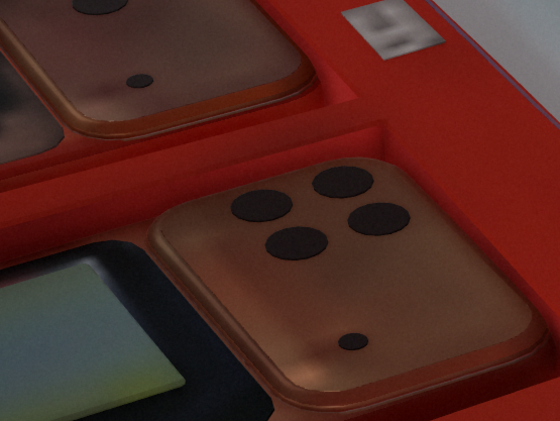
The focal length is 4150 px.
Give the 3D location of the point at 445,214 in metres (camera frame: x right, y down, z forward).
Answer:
(0.029, 0.001, 0.734)

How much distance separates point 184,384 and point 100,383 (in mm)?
14

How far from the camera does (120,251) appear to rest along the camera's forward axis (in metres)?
0.73

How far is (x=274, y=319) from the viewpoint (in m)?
0.71

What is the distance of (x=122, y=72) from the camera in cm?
78.6

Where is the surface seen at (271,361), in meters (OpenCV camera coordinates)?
(-0.001, 0.025, 0.695)

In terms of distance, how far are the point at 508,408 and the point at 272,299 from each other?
0.191 ft

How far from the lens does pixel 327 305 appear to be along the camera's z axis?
70.9 cm

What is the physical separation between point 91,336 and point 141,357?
12 millimetres

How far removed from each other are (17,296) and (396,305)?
0.07 meters

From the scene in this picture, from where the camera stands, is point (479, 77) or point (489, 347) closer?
point (489, 347)

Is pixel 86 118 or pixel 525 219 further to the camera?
pixel 86 118

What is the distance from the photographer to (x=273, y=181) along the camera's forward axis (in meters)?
0.75

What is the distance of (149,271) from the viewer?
72.7 cm

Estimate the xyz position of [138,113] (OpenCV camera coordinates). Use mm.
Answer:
(-26, -18, 772)

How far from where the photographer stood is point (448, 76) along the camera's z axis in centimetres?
76.8

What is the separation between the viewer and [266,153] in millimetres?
749

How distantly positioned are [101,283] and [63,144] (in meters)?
0.05

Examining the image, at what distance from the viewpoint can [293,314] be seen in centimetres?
70.8

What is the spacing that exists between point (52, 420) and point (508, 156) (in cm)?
10.5
